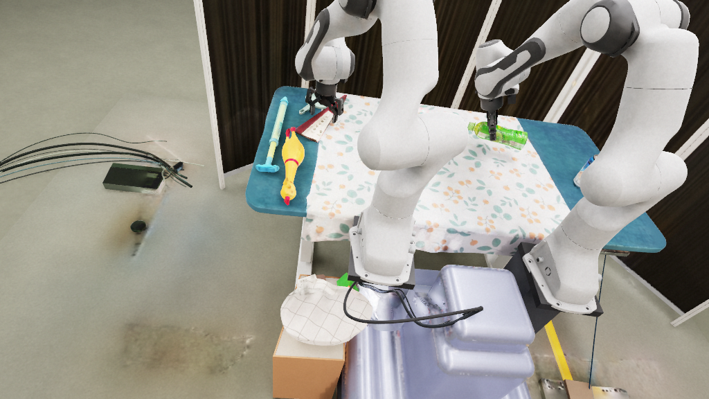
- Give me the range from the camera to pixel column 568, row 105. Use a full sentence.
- The distance between the camera and pixel column 568, row 105 comes out to 1.86 m.
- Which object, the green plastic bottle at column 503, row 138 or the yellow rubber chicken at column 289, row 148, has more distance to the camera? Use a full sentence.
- Between the yellow rubber chicken at column 289, row 148 and the green plastic bottle at column 503, row 138, the one that lies farther from the camera is the green plastic bottle.
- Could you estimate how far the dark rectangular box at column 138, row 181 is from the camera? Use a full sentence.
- The distance between the lens and the dark rectangular box at column 138, row 181 is 1.96 m.
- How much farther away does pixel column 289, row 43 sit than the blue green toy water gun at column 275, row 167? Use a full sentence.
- The camera's distance to pixel column 289, row 43 is greater than its distance to the blue green toy water gun at column 275, row 167 by 0.63 m.
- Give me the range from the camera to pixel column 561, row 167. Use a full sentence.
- The distance from the camera to pixel column 561, row 167 is 1.44 m.
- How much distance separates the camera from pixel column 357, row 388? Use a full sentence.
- The camera sees pixel column 357, row 388 at a depth of 1.08 m.
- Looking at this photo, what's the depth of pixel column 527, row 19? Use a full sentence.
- Pixel column 527, row 19 sits 1.83 m from the camera.
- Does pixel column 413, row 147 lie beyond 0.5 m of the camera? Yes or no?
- yes
